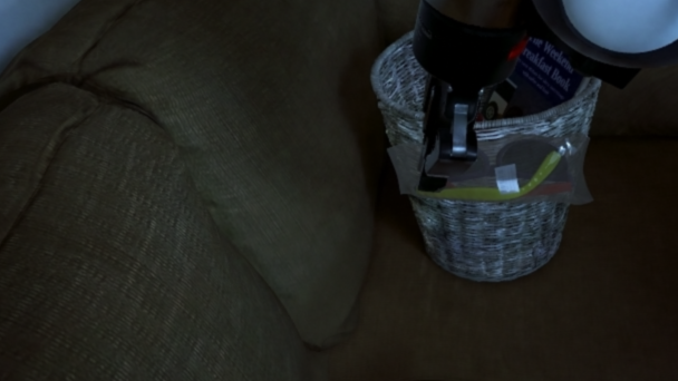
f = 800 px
**Pick the nearer of point (368, 349) and point (648, 129).**
Point (368, 349).

**Find the distance between point (268, 309) and the camera.**
Roughly 80.6 centimeters from the viewpoint.

**distance from camera to point (341, 284)?**
Looks like 101.7 centimeters.

**Which is closer: point (368, 64), point (553, 113)?**
Point (553, 113), I think.

**What's the distance from my viewpoint to point (77, 251)?**
Roughly 62.9 centimeters from the viewpoint.

**Give me the direct distance from point (341, 284) to point (368, 349).**
It comes to 9.3 centimeters.

**In the actual world, point (77, 251) is how far from point (368, 64)?**
approx 67.2 centimeters

